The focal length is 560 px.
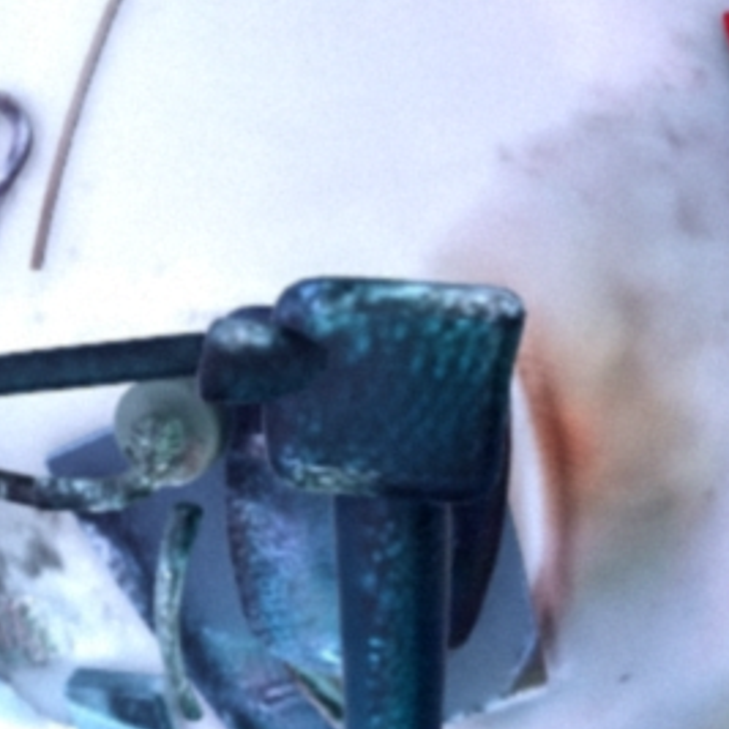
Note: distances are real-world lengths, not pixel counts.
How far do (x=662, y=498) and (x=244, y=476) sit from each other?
0.206 metres

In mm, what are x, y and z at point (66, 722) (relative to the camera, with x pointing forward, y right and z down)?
(264, -195, 216)

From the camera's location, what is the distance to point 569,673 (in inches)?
10.18

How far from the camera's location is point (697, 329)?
0.242 m

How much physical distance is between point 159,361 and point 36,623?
248 millimetres

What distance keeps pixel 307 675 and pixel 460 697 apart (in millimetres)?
86

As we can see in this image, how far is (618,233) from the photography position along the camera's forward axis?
0.238m

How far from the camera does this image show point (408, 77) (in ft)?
0.764

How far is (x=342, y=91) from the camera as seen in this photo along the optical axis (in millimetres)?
234

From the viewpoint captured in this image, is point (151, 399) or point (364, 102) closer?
point (151, 399)

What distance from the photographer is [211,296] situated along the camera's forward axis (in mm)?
242

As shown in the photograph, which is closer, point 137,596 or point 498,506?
point 498,506

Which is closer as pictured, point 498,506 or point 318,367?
point 318,367

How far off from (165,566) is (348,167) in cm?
17.9

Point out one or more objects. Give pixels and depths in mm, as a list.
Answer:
- dark cord [31,369]: 100 mm

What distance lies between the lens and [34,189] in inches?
9.33

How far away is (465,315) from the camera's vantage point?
0.111 m

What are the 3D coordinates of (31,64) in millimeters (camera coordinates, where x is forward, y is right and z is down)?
(231, -170, -169)
